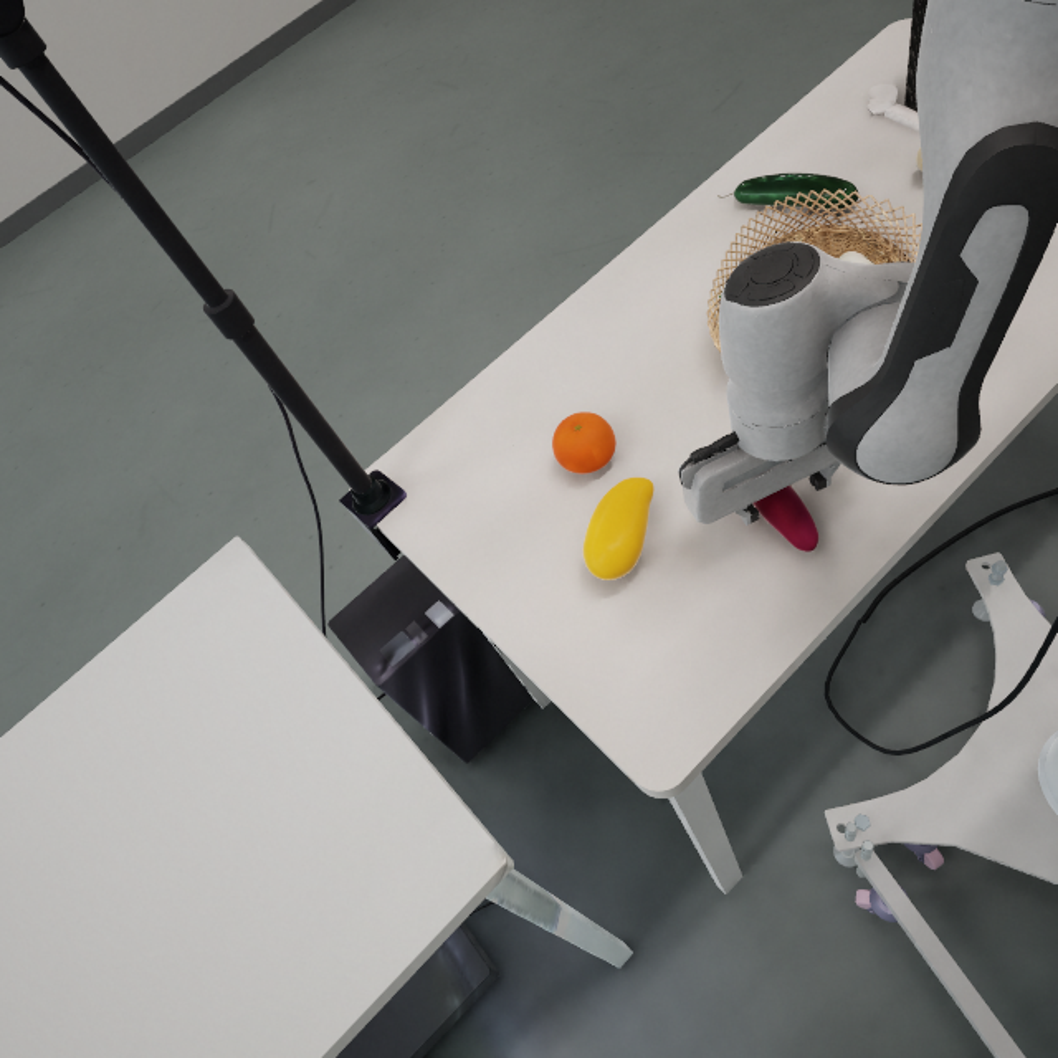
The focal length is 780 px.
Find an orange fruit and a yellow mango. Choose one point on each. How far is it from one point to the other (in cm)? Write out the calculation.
Orange fruit: pixel (582, 435), depth ≈ 91.1 cm
Yellow mango: pixel (615, 533), depth ≈ 82.2 cm
Difference across the image ≈ 11.7 cm
Depth difference = 91.1 - 82.2 = 8.9 cm
Distance = sqrt(difference across the image^2 + depth difference^2) = sqrt(11.7^2 + 8.9^2) = 14.7 cm
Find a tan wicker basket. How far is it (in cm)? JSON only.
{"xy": [845, 235], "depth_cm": 101.8}
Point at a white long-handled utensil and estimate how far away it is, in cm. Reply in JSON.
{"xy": [885, 104], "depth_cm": 117.3}
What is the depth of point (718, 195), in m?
1.150
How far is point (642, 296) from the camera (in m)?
1.102
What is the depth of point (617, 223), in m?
2.452
